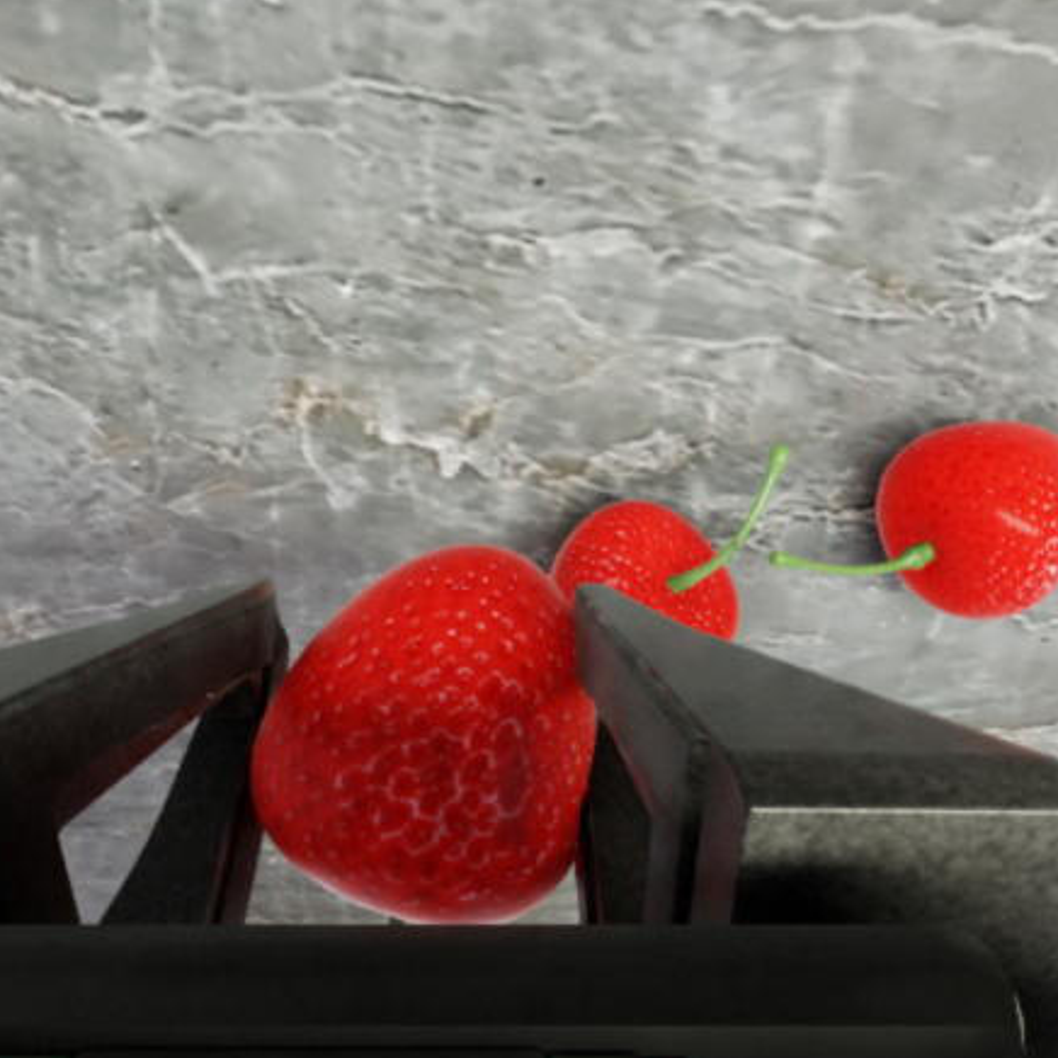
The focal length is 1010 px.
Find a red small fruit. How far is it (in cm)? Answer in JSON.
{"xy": [423, 806], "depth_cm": 9.9}
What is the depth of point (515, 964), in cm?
4.0
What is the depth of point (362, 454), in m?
0.210
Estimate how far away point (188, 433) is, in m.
0.207
